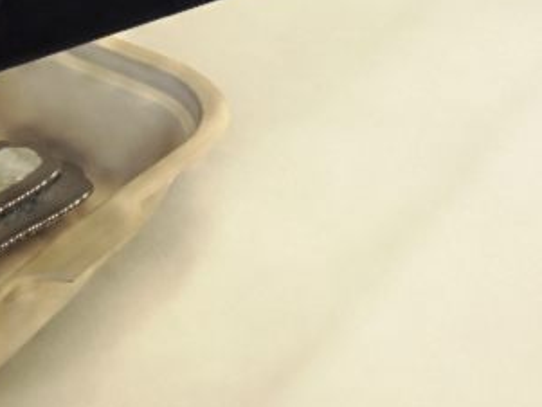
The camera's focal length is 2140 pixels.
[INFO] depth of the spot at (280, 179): 502 millimetres
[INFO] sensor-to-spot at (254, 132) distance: 516 millimetres
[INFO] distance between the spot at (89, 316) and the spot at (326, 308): 52 millimetres
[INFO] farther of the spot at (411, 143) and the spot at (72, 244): the spot at (411, 143)
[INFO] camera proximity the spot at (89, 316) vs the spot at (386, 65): the spot at (89, 316)
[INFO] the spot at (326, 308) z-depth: 468 millimetres
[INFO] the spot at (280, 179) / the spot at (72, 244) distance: 88 millimetres
